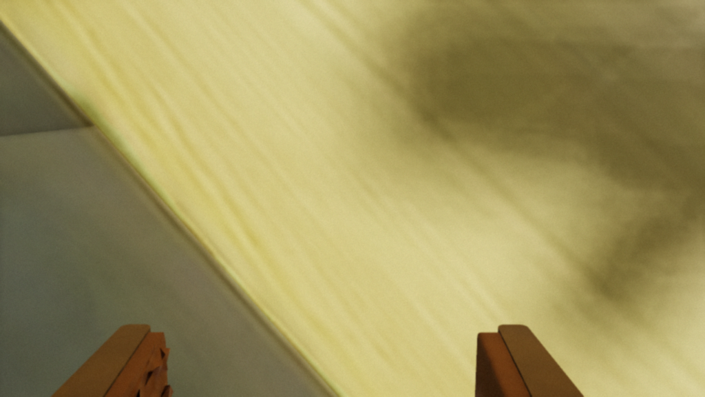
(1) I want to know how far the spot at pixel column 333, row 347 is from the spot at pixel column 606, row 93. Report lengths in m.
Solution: Roughly 0.119 metres.
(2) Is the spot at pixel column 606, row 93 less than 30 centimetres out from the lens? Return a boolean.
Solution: true
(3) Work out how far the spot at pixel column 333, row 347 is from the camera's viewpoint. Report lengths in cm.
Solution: That's 24.1 centimetres.
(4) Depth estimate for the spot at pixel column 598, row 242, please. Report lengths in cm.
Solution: Somewhere near 18.6 centimetres.
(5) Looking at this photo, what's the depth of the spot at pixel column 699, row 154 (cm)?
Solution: Approximately 16.8 centimetres.
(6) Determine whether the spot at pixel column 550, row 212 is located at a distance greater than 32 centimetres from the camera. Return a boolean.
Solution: false
